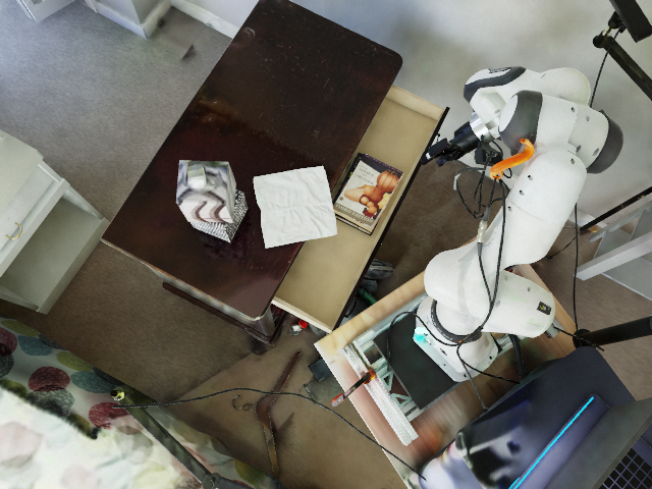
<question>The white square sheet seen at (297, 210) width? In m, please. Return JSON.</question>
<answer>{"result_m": 0.20}</answer>
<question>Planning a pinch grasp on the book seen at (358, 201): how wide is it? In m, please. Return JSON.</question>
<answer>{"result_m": 0.13}</answer>
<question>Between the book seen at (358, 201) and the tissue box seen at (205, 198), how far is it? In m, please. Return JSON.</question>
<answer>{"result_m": 0.51}</answer>
